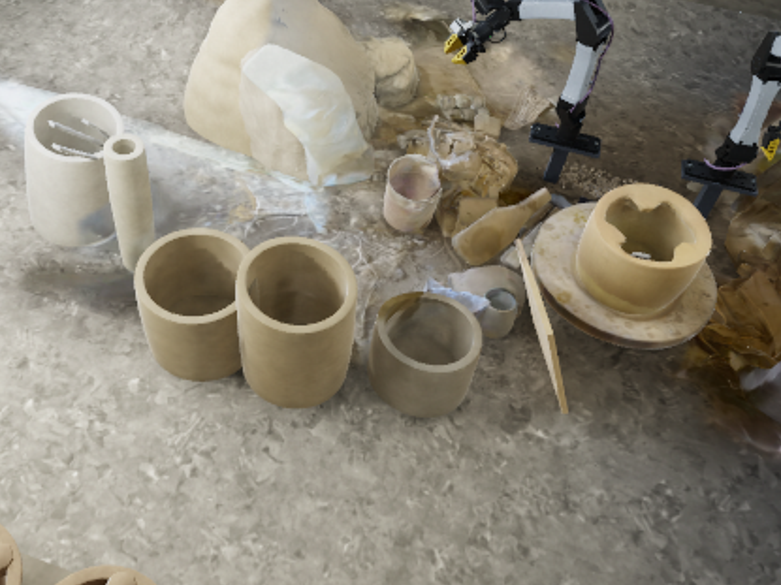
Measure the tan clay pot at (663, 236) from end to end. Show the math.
True size ≈ 33.2 cm
Edge pixels: (612, 308), (671, 190)
Size in the image = √((671 − 612)² + (308 − 190)²) = 132 px
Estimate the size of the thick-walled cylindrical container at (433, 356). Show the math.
True size ≈ 30.9 cm
Edge pixels: (408, 415), (438, 293)
Size in the image = √((438 − 408)² + (415 − 293)²) = 126 px
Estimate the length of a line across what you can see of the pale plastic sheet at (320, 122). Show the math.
True size ≈ 48.8 cm
Edge pixels: (273, 45), (357, 182)
Size in the image = √((357 − 273)² + (182 − 45)²) = 161 px
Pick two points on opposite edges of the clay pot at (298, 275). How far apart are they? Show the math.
True size ≈ 26.8 cm
Edge pixels: (237, 322), (355, 322)
Size in the image = 355 − 237 = 118 px
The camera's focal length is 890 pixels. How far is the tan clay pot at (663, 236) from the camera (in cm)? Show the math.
Depth = focal length × true size / size in the image = 890 × 33.2 / 132 = 223.8 cm
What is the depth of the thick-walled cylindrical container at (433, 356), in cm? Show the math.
Depth = focal length × true size / size in the image = 890 × 30.9 / 126 = 218.3 cm
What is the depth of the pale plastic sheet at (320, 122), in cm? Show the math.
Depth = focal length × true size / size in the image = 890 × 48.8 / 161 = 269.8 cm
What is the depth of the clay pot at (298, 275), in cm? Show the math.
Depth = focal length × true size / size in the image = 890 × 26.8 / 118 = 202.1 cm
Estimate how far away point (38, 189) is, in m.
2.400
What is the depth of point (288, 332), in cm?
190.6
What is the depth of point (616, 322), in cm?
219.7
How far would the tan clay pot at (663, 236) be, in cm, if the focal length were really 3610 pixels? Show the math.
Depth = focal length × true size / size in the image = 3610 × 33.2 / 132 = 908.0 cm
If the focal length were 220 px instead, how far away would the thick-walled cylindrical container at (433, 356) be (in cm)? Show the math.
Depth = focal length × true size / size in the image = 220 × 30.9 / 126 = 54.0 cm
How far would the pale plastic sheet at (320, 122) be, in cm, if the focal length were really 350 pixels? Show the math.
Depth = focal length × true size / size in the image = 350 × 48.8 / 161 = 106.1 cm
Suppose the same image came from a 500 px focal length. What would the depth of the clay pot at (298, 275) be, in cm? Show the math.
Depth = focal length × true size / size in the image = 500 × 26.8 / 118 = 113.6 cm
